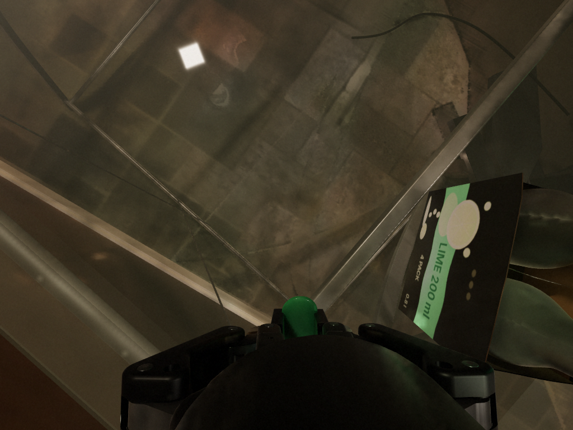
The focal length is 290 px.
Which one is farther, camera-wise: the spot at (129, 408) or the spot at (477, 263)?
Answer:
the spot at (477, 263)
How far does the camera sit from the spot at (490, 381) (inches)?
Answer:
4.0 inches
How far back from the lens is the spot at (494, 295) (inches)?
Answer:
6.3 inches
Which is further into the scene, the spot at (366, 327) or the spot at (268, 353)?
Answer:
the spot at (366, 327)
